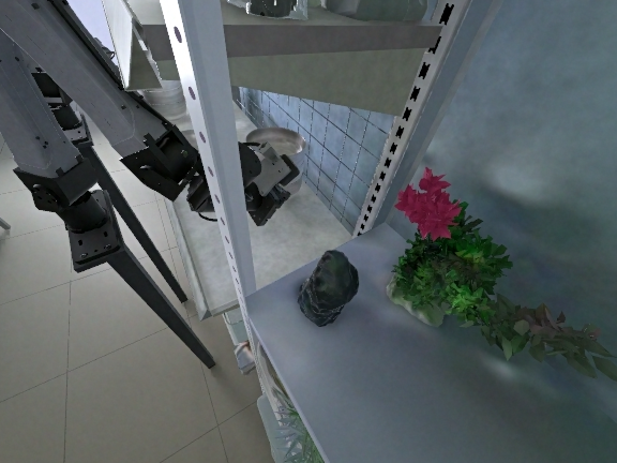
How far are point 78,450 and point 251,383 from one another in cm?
76.4

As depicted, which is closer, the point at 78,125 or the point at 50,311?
the point at 78,125

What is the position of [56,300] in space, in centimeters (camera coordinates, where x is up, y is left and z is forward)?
(-42.9, 155.8, 149.7)

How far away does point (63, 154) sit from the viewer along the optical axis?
37.0cm

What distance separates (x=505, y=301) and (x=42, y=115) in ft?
2.027

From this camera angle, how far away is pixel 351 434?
0.812ft

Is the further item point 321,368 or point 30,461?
point 30,461

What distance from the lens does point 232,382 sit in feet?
4.240

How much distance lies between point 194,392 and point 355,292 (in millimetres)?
1403

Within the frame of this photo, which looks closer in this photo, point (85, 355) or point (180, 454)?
point (180, 454)

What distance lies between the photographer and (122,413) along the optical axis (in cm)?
117.0

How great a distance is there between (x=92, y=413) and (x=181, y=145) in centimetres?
154.3

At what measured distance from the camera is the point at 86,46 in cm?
25.1

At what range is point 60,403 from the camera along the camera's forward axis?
1.175 meters

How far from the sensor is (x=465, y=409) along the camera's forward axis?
0.272m

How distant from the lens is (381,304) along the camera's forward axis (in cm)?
34.6

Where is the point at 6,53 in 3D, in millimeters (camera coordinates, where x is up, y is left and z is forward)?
(202, 342, 275)

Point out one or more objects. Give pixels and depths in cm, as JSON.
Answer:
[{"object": "dark rock ornament", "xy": [334, 285], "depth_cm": 24.9}, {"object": "green plastic plant", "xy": [440, 285], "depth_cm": 27.5}]
